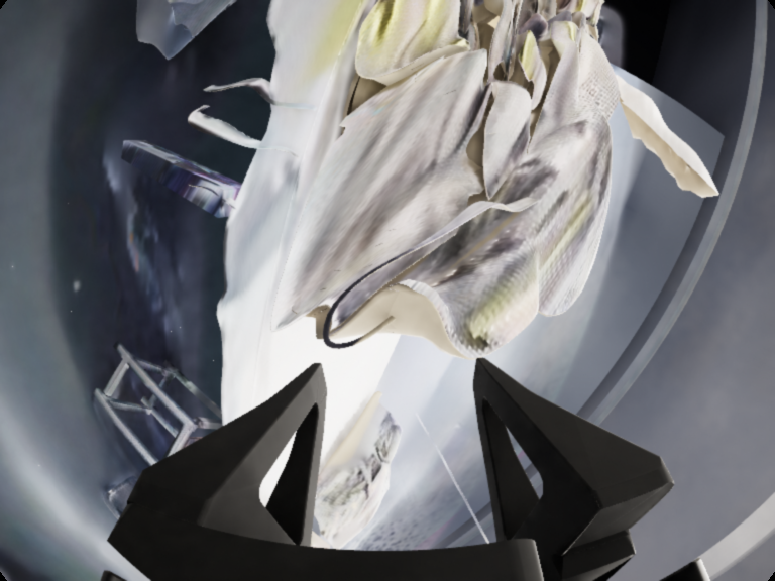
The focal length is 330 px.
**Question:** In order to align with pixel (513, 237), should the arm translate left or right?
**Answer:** For pixel (513, 237), it's right.

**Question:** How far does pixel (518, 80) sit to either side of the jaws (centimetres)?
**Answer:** It comes to 14.5 cm right.

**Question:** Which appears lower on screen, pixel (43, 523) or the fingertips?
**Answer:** Pixel (43, 523) is lower in the camera image.

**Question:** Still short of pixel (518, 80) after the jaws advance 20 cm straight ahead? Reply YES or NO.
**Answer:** YES

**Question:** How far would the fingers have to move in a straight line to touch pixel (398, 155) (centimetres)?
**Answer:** About 24.7 cm.

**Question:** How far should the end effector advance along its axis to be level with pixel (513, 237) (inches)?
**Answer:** 6.6 in along the approach axis.

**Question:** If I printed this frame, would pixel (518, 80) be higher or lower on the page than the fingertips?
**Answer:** Pixel (518, 80) is higher in the frame.

